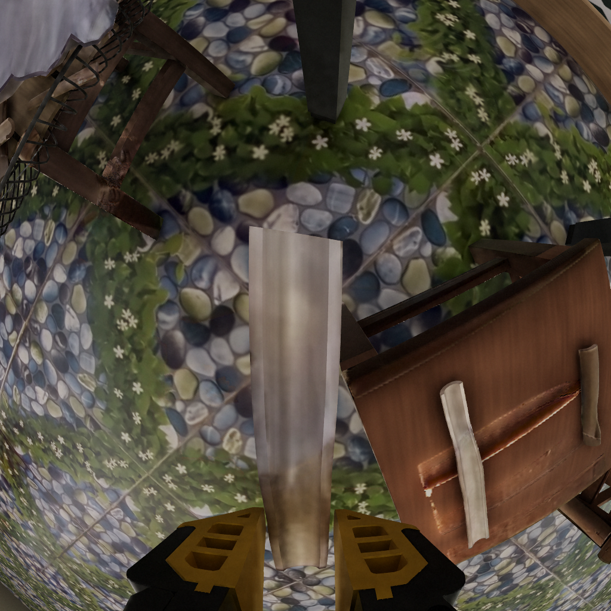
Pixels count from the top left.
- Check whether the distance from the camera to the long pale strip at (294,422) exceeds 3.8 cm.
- Yes.
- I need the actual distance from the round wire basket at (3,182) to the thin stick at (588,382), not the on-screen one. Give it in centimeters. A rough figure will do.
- About 41 cm.
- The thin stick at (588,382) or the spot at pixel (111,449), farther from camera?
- The spot at pixel (111,449).
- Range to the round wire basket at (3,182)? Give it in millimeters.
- About 105 mm.
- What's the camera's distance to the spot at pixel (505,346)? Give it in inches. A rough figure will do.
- About 7 in.
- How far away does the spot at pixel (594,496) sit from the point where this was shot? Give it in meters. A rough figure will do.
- About 0.25 m.
